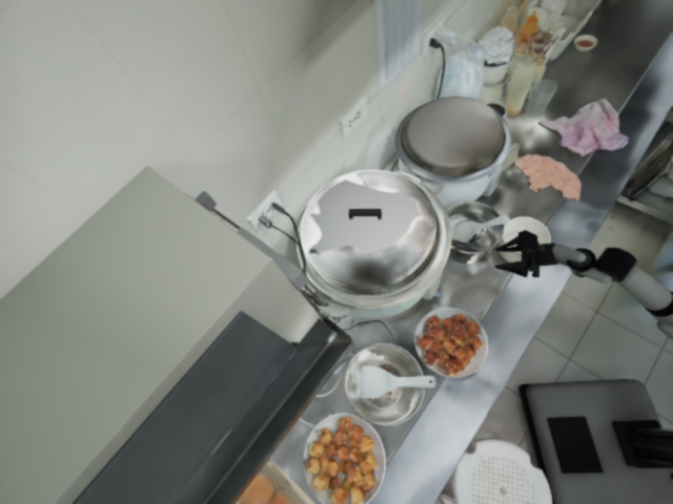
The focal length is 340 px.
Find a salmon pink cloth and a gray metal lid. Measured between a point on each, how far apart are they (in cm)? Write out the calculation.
Salmon pink cloth: at (545, 167), depth: about 128.2 cm
Gray metal lid: at (461, 131), depth: about 109.4 cm
Gap in the image plane: about 39.0 cm
Depth gap = 128.2 - 109.4 = 18.8 cm
Straight-line distance = sqrt(gap in the image plane^2 + depth gap^2) = sqrt(39.0^2 + 18.8^2) = 43.3 cm
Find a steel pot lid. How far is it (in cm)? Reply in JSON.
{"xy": [350, 223], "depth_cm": 96.7}
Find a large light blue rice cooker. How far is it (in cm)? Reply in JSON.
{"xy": [338, 307], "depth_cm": 95.0}
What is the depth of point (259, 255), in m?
0.488
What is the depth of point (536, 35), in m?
1.393
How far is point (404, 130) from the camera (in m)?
1.157
